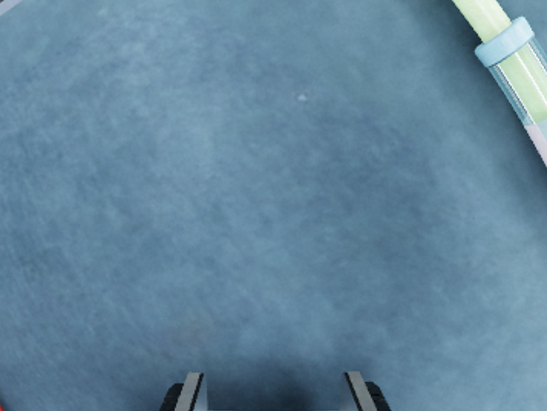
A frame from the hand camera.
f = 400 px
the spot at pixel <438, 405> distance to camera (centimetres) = 18.8
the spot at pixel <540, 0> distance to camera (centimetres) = 16.8
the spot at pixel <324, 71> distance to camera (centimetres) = 17.2
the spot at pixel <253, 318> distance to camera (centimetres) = 18.3
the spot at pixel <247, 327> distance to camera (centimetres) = 18.3
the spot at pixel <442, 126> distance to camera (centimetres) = 17.5
